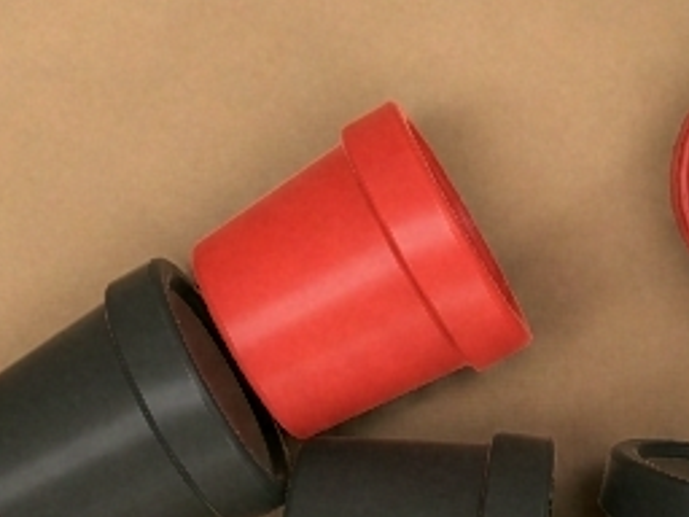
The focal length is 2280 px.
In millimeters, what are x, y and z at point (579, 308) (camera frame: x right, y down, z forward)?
(27, 6, 261)

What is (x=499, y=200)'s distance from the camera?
0.261m

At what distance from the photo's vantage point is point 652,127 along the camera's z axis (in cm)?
26.1

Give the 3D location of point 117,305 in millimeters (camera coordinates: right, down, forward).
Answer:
(-24, 5, 237)

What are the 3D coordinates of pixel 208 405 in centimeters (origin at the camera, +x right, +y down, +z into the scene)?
(-1.4, 1.5, 23.0)

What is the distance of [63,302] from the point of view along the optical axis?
0.261 m

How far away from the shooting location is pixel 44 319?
26.1 cm

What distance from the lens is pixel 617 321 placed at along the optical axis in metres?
0.262

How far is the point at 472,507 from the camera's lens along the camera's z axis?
235 mm

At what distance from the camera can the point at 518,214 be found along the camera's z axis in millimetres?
261

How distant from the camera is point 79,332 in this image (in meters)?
0.240

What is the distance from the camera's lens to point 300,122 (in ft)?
0.856
